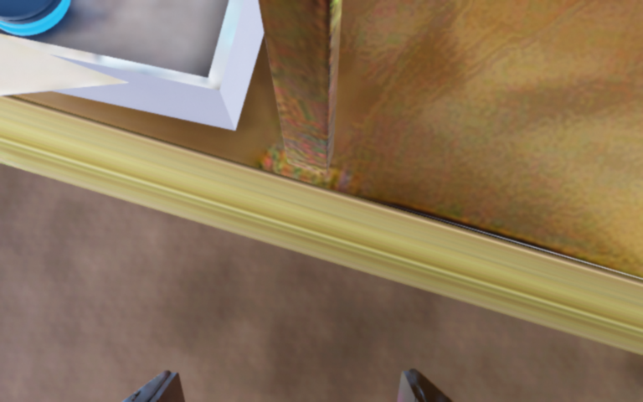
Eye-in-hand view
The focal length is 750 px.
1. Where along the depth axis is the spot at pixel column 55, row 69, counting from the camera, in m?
roughly 0.325 metres
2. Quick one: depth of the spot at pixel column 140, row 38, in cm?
roughly 39.2 centimetres
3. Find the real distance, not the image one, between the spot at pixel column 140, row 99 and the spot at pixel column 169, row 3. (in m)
roughly 0.062 metres
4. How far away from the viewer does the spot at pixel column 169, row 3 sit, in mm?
roughly 395 millimetres
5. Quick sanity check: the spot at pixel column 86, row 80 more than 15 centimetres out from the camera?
yes
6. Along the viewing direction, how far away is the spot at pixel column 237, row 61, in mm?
roughly 345 millimetres
